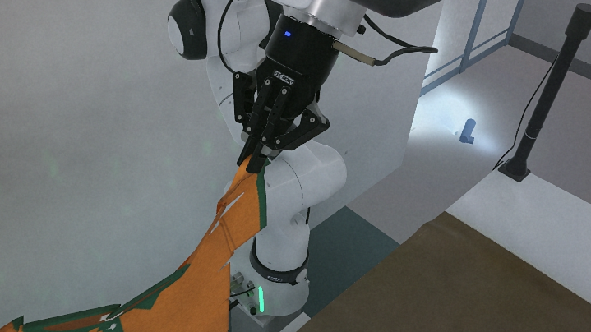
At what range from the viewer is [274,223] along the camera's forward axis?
965 millimetres

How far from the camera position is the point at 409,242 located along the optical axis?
4.044 ft

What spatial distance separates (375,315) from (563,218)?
1.971ft

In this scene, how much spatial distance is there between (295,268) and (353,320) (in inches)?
6.25

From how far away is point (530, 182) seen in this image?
1.433 m

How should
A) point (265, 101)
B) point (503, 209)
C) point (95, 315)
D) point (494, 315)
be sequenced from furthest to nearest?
point (503, 209)
point (494, 315)
point (265, 101)
point (95, 315)

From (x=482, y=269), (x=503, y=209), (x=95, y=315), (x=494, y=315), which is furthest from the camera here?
(x=503, y=209)

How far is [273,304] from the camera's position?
1158mm

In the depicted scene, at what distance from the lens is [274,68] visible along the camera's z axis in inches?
22.92

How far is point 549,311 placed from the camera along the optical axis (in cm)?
111.0

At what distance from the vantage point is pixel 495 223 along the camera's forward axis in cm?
130.4

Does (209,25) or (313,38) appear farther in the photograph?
(209,25)

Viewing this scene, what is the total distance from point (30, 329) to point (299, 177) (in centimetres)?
57.3

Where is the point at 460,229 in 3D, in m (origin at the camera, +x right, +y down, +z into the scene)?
(0.399, 0.154, 1.276)

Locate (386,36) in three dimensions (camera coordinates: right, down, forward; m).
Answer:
(0.108, -0.153, 0.624)

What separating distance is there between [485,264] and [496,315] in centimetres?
13.7

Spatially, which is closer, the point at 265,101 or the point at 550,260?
the point at 265,101

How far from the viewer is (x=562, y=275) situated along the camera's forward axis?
1.191 metres

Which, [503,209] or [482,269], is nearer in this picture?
[482,269]

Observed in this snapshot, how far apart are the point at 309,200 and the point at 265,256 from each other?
179 mm

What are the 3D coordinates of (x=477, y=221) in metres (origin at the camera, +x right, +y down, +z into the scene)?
(0.449, 0.137, 1.304)

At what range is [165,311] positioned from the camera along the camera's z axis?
617 millimetres

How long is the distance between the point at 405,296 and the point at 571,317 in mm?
346
